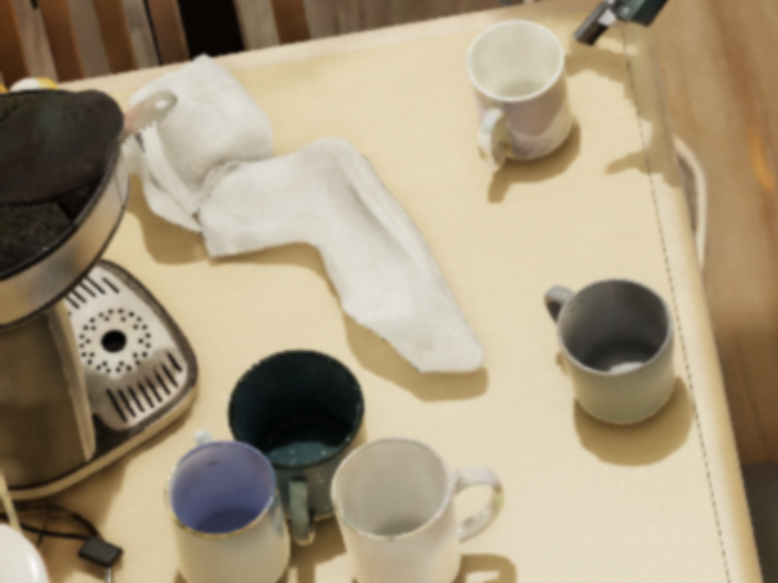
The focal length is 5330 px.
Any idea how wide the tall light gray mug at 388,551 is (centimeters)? 12
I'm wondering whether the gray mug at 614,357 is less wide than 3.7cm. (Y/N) N
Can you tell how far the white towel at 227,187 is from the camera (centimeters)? 429
